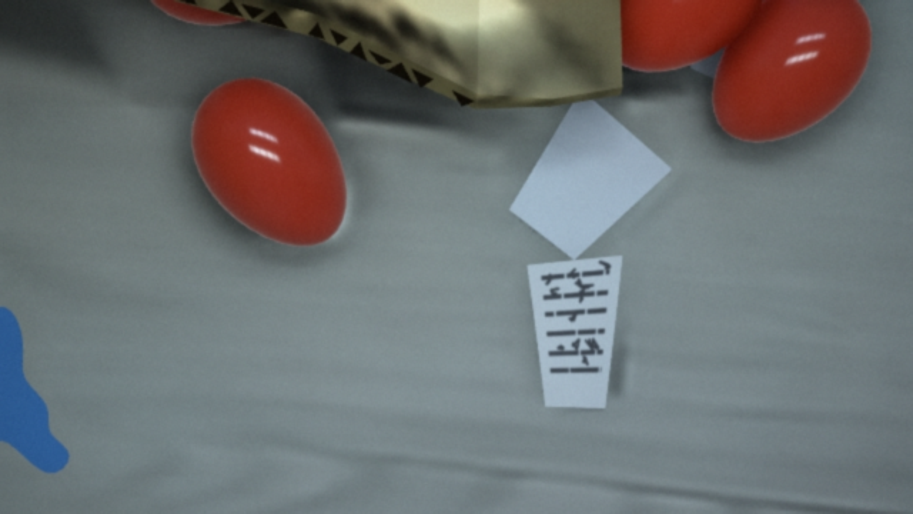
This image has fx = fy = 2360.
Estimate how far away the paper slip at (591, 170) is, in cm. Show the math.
Actual size ~ 3.1 cm
Edge pixels: (538, 232), (627, 130)
Size in pixels = sqrt((627 - 538)**2 + (232 - 130)**2) = 135 px
Distance from the camera = focal length * actual size / size in pixels = 2360 * 3.1 / 135 = 54.2 cm
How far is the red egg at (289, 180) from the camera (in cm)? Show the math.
Actual size ~ 4.0 cm
Edge pixels: (206, 97), (337, 228)
Size in pixels = sqrt((337 - 206)**2 + (228 - 97)**2) = 185 px
Distance from the camera = focal length * actual size / size in pixels = 2360 * 4.0 / 185 = 51.0 cm
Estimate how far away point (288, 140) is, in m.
0.495
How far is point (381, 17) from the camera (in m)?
0.488
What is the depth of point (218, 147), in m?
0.495
